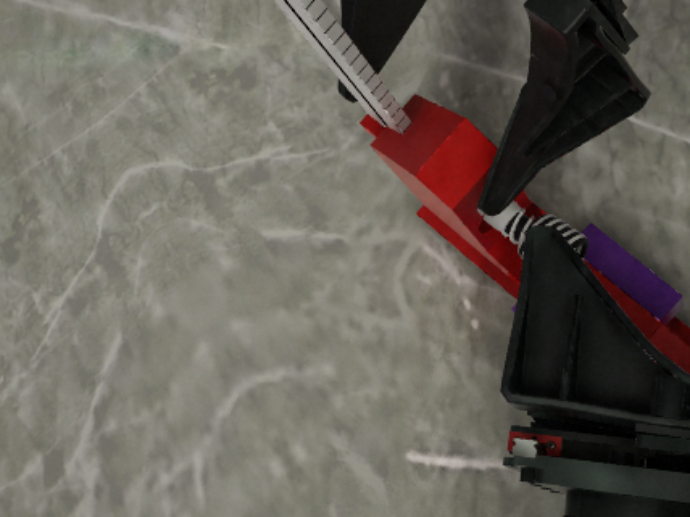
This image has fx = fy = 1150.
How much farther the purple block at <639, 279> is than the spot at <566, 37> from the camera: 16.0 centimeters.
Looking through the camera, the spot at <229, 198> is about 64.0 centimeters away.
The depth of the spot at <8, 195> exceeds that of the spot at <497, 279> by 10.8 centimeters.
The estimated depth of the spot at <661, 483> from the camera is 41.9 centimeters.
